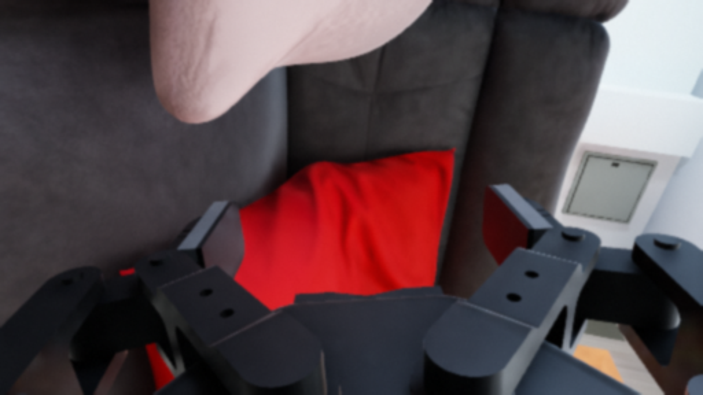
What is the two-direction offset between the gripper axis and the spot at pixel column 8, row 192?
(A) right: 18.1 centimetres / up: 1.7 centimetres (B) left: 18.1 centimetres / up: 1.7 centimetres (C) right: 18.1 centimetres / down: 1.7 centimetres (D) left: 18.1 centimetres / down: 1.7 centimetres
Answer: (D)
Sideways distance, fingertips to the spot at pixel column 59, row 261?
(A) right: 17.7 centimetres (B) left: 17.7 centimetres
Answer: (B)
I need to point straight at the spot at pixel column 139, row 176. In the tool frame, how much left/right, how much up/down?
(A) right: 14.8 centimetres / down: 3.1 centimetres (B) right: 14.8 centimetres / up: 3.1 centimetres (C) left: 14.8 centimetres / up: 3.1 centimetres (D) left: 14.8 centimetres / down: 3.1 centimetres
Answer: (D)
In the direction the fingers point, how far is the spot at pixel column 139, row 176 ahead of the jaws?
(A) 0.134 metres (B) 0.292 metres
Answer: (A)
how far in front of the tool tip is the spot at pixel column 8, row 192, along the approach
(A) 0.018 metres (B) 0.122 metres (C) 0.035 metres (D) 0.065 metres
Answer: (D)
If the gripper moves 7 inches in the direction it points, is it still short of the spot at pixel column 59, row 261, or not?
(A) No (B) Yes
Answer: (A)
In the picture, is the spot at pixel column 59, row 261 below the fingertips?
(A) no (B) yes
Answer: (B)
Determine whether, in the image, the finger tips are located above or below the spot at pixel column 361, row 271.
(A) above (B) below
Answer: (A)
